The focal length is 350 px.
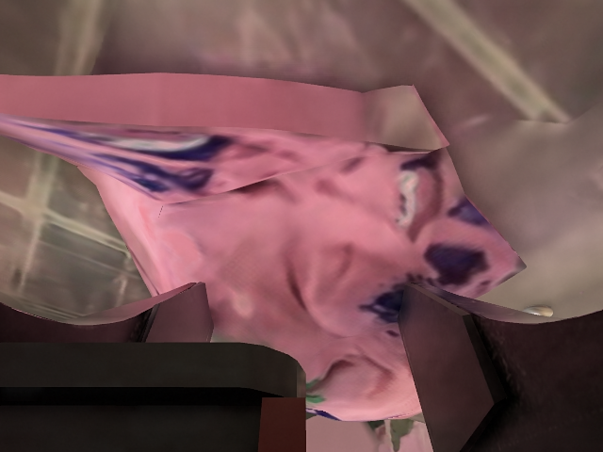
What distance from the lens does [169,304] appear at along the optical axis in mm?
94

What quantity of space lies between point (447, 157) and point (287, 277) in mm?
65

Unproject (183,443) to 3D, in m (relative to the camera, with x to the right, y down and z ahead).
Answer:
(-0.007, 0.013, 0.020)

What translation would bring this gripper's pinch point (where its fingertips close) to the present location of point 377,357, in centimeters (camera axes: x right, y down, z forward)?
(3.0, 3.5, 0.7)

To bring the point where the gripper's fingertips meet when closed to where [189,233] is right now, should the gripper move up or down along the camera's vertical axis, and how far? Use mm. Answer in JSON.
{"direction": "up", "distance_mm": 17}

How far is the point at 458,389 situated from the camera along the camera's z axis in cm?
8.7

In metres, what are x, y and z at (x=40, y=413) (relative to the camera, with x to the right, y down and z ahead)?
(-0.016, 0.012, 0.022)

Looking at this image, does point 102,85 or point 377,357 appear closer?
point 102,85

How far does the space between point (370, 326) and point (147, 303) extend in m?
0.083

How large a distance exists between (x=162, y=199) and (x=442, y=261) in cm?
9.8

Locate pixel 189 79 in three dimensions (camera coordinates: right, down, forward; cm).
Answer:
(-2.5, -3.2, 7.8)

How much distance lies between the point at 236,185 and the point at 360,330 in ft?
0.244

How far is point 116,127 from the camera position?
0.234ft

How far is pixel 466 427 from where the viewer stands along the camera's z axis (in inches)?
3.28

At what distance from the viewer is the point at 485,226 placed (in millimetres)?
126

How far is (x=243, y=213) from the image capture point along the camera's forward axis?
11.4 centimetres

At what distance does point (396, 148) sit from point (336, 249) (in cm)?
3.8

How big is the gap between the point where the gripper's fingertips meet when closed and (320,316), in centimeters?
1.7

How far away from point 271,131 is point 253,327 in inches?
2.97

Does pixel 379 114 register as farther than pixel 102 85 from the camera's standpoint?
Yes

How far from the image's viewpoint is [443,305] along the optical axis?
94mm

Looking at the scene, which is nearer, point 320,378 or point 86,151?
point 86,151

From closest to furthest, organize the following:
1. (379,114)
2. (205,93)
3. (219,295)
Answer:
(205,93), (379,114), (219,295)

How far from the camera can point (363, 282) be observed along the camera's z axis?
12.7 cm

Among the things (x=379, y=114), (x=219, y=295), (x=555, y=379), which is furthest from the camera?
(x=219, y=295)

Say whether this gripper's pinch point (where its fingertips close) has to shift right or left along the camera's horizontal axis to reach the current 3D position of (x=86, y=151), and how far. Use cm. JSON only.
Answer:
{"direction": "left", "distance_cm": 5.5}

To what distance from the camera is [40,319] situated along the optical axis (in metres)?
0.053
